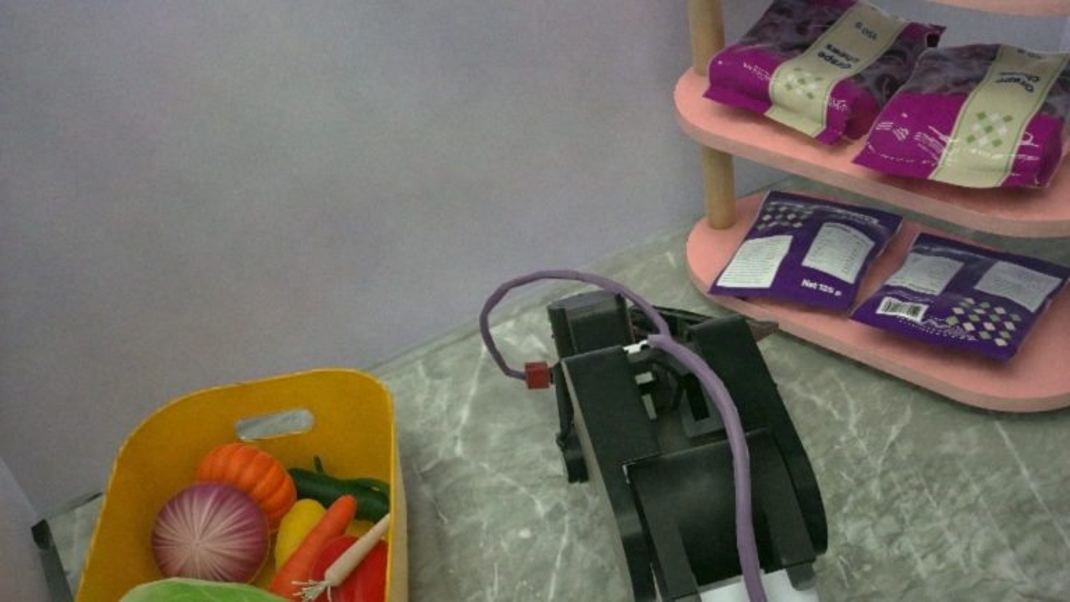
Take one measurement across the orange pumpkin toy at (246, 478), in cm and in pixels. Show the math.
Physical size ~ 7.8 cm
Edge pixels: (210, 452), (291, 510)
Size in pixels = sqrt((291 - 210)**2 + (510 - 452)**2) = 100 px
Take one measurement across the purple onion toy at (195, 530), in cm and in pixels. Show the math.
Physical size ~ 8.7 cm
Edge pixels: (153, 528), (268, 535)
Size in pixels = sqrt((268 - 153)**2 + (535 - 528)**2) = 115 px
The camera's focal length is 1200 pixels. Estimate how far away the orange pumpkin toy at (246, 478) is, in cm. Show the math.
Distance from the camera = focal length * physical size / size in pixels = 1200 * 7.8 / 100 = 93.6 cm
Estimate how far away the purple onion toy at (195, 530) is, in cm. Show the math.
Distance from the camera = focal length * physical size / size in pixels = 1200 * 8.7 / 115 = 90.8 cm
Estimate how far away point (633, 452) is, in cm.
54.4
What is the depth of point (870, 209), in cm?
112.9
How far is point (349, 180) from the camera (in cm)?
106.0
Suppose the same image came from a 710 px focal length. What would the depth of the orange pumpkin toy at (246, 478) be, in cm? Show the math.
Distance from the camera = focal length * physical size / size in pixels = 710 * 7.8 / 100 = 55.4 cm
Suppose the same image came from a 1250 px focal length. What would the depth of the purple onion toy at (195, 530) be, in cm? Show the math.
Distance from the camera = focal length * physical size / size in pixels = 1250 * 8.7 / 115 = 94.6 cm
